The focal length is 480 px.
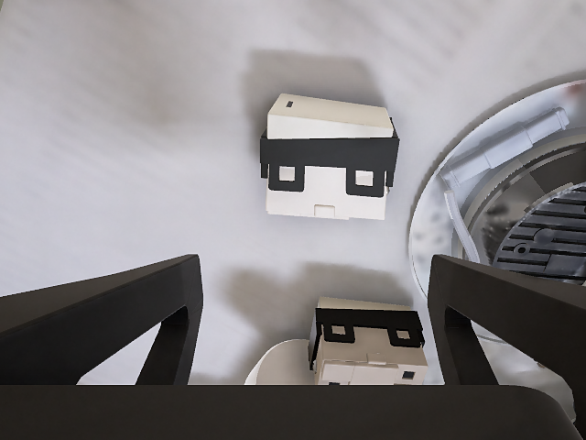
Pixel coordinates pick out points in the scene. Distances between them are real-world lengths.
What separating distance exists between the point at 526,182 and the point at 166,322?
12.1cm

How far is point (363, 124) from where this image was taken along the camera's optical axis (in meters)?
0.140

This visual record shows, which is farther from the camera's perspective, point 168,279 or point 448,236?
point 448,236

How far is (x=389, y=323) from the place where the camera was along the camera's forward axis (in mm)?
194

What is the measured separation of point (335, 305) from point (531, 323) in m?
0.135

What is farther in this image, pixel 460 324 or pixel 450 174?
pixel 450 174

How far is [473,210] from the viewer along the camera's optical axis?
0.171m

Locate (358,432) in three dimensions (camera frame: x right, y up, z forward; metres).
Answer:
(0.005, -0.016, 0.035)

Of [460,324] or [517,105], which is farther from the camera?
[517,105]

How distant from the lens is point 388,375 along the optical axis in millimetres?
178

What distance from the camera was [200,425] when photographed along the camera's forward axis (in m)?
0.036

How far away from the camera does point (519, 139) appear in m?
0.158

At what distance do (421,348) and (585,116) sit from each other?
0.100m

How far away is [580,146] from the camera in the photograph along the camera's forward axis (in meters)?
0.154

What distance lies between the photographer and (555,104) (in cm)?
15.5

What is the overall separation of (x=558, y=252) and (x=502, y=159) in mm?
37

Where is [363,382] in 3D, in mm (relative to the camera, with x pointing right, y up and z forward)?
(27, -61, 180)

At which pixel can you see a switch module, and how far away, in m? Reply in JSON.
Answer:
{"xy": [315, 168], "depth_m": 0.149}
